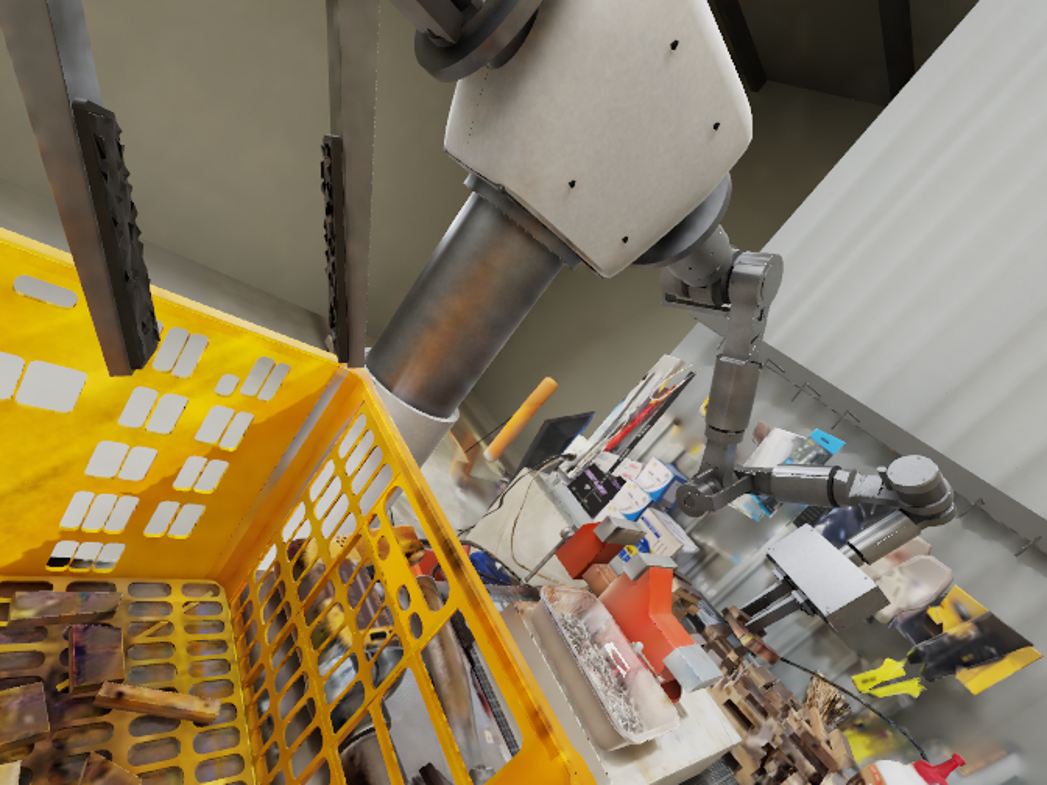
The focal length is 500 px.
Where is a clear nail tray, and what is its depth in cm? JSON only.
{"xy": [592, 686], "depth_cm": 45.2}
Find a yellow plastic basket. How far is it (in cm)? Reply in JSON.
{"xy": [264, 491], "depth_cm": 39.1}
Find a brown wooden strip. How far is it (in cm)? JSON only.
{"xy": [92, 609], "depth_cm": 34.0}
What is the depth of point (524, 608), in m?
0.547
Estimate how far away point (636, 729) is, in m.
0.489
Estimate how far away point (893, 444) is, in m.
0.969
